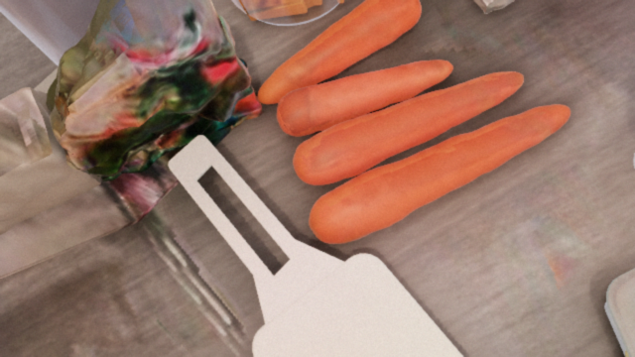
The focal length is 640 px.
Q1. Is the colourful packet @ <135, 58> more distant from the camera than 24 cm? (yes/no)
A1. Yes

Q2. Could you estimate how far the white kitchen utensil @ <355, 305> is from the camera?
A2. 41.8 cm or so.

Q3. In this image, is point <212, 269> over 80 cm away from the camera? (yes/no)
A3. No

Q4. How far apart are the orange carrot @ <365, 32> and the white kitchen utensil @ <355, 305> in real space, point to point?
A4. 21.6 cm

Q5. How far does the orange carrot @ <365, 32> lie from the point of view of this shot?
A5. I'd say 50.1 cm.

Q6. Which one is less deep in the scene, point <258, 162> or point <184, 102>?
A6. Point <184, 102> is nearer the lens.

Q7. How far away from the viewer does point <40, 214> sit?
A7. Close to 51.7 cm.

